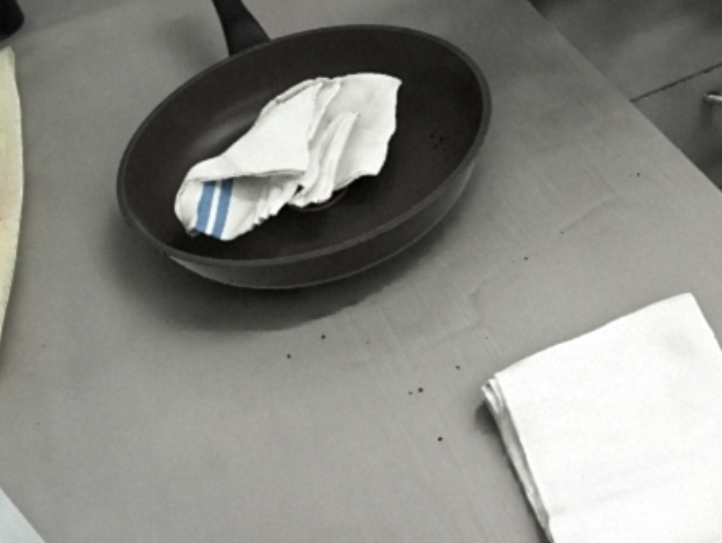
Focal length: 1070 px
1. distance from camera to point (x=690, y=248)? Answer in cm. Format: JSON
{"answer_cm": 76.7}
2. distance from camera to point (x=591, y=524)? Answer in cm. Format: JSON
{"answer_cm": 60.5}
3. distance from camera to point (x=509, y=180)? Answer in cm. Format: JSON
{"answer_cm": 86.9}
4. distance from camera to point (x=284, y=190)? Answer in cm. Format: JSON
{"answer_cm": 84.4}
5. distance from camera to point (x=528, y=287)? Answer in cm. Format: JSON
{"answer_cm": 77.7}
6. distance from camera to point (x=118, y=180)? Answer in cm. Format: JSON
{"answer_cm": 89.1}
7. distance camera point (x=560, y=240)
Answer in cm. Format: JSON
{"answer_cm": 80.5}
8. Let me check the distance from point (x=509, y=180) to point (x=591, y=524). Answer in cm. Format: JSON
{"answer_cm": 34.3}
